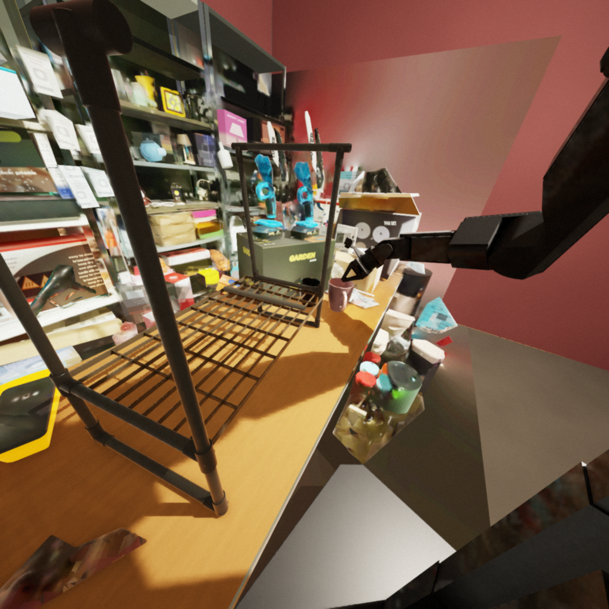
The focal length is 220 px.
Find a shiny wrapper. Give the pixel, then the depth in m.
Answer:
(65,560), 0.267 m

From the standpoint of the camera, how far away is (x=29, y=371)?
965 millimetres

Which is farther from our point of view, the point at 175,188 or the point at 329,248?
the point at 175,188

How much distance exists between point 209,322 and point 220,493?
30.9 centimetres

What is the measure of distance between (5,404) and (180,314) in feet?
1.013

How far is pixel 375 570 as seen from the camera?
60.1 cm

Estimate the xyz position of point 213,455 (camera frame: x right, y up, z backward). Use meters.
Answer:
(-0.105, -0.175, -0.255)

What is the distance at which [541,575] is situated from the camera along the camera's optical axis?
228 mm

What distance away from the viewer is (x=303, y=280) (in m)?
0.845

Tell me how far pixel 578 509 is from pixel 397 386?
32.41 inches

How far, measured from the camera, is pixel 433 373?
47.24 inches

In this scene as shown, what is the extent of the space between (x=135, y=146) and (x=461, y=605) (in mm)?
2155

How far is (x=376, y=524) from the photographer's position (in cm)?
68.3

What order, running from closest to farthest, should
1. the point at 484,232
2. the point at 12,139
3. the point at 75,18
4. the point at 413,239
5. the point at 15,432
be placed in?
the point at 75,18, the point at 15,432, the point at 484,232, the point at 413,239, the point at 12,139

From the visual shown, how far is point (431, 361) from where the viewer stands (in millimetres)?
1123

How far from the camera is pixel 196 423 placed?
22.0 cm

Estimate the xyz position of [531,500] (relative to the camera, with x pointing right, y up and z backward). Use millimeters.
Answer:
(257, -223, -250)

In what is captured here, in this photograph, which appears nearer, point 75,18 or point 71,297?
point 75,18
